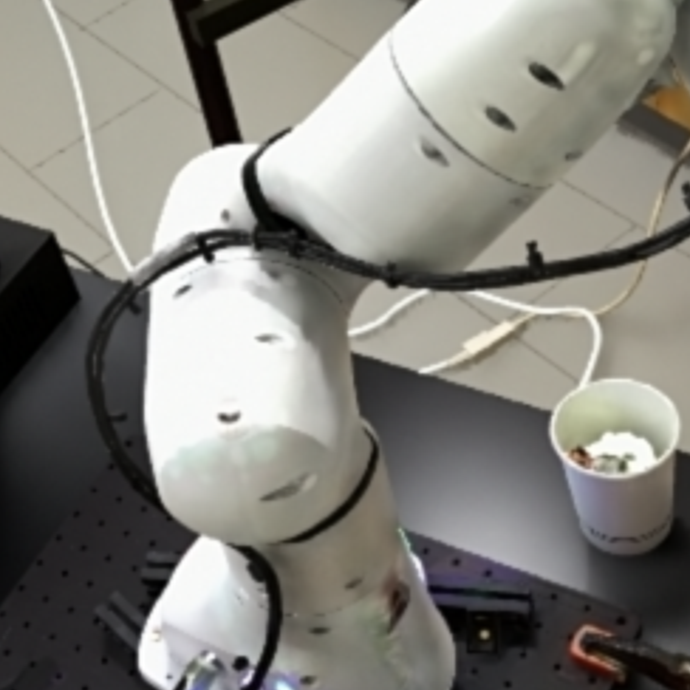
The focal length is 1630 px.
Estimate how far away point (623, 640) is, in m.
1.094
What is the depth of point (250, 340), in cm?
81.8
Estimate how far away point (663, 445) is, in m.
1.174
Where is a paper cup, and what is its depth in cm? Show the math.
Pixel: (617, 510)
Opposite edges: (616, 378), (616, 553)
Span in the image = 553 - 378 = 175 px
Physical span ≈ 12.8 cm
Depth = focal length * physical span / span in the image = 1630 * 12.8 / 175 = 119.2 cm
